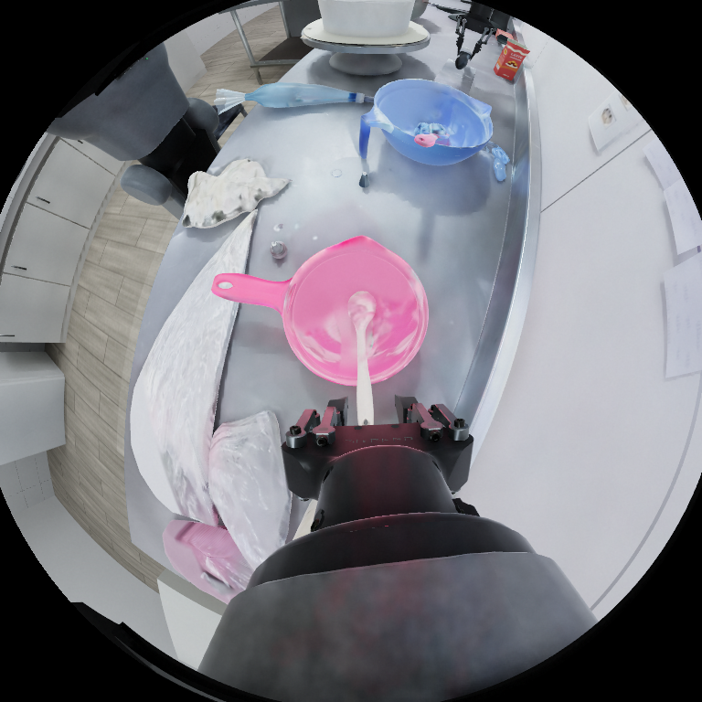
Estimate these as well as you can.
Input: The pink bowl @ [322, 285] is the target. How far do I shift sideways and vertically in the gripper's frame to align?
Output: Left by 2.4 inches, then up by 4.7 inches
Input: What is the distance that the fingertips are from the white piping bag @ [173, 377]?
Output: 12.9 inches
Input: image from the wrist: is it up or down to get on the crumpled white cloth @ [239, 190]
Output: Up
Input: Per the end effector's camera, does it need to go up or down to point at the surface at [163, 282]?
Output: Up
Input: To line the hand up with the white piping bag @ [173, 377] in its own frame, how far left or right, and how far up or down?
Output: Left by 12.2 inches, then down by 0.5 inches
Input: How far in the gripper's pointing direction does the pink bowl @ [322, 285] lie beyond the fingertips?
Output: 5.1 inches
